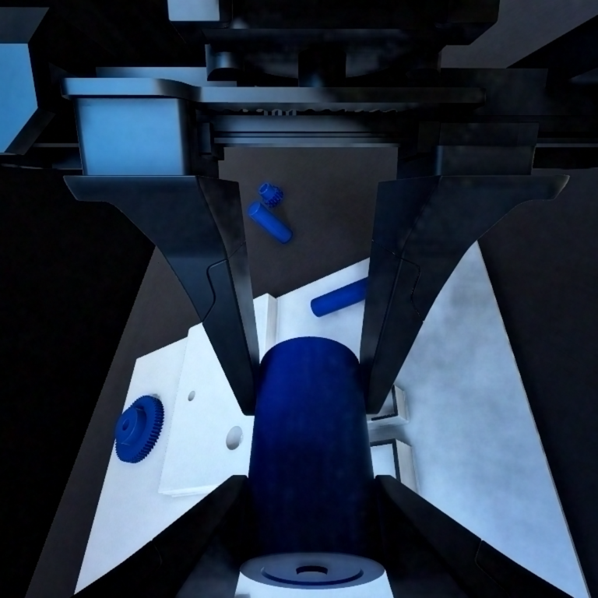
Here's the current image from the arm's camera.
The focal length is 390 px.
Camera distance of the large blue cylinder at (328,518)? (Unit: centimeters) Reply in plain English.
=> Approximately 8.3 centimeters.
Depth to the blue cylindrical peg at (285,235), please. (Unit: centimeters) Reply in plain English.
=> Depth: 38.4 centimeters.
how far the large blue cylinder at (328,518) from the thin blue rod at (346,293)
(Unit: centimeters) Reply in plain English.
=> My estimate is 20.6 centimeters.
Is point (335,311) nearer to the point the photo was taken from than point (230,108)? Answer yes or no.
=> No
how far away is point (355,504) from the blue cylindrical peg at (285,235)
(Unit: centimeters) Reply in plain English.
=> ~31.7 centimeters
